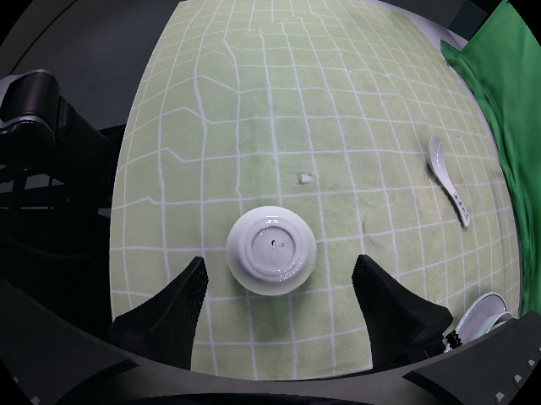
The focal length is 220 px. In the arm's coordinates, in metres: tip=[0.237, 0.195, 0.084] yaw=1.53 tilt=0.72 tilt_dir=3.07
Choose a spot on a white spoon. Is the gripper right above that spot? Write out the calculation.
White spoon: pixel (436, 167)
Spot straight below the gripper: (276, 265)
Gap right in the picture ≈ 0.214 m
Gap up in the picture ≈ 0.108 m
Picture right, in the arm's axes = (cos(yaw), sin(yaw)) = (cos(1.53), sin(1.53)) = (0.041, 0.999)
Picture up, in the arm's axes = (-sin(yaw), cos(yaw)) = (-0.999, 0.041)
Move = gap right × picture right + gap up × picture up = 0.214 × (0.041, 0.999) + 0.108 × (-0.999, 0.041) = (-0.099, 0.218) m
New position = tip + move = (0.237, 0.195) + (-0.099, 0.218) = (0.138, 0.413) m
Distance to move = √((-0.099)² + 0.218²) = 0.239 m
Lined up (within 0.02 m)? 0.239 ≥ 0.02, so no
